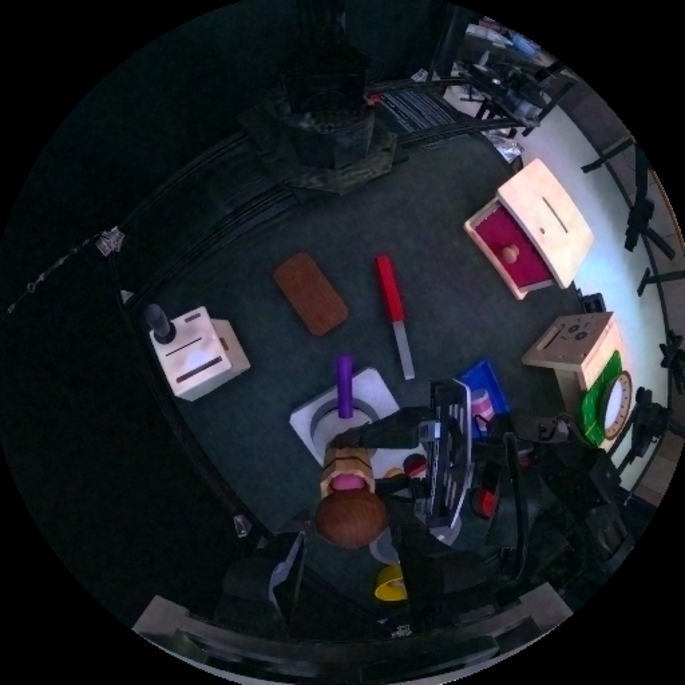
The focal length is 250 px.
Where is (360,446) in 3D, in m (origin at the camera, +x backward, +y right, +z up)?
(-0.195, 0.015, -0.088)

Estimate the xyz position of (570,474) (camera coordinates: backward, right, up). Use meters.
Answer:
(-0.137, 0.217, -0.125)

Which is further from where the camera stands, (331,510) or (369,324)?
(369,324)

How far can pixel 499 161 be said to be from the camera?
0.316 meters

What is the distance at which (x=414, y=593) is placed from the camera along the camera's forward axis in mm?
71

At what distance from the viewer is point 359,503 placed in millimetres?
115

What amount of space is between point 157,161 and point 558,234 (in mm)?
643

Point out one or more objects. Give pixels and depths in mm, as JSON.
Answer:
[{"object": "red handled utensil", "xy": [399, 331], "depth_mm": 312}, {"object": "cap", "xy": [353, 527], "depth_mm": 109}, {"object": "white slotted block", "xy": [212, 348], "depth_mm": 213}, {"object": "brown slab", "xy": [305, 281], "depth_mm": 312}, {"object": "wooden structure", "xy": [592, 337], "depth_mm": 208}, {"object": "wooden box", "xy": [537, 226], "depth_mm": 209}]

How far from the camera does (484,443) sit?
0.187 meters

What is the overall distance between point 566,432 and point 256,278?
1.376 ft

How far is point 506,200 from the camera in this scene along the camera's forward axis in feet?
0.684

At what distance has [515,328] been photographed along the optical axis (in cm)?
32.2

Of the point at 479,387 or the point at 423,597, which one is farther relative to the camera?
the point at 479,387

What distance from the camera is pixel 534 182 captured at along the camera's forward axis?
0.208m

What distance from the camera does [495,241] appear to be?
28.6 centimetres

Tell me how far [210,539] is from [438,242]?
543 millimetres

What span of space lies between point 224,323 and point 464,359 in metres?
0.336

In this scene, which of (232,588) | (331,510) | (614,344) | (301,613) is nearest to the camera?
(232,588)
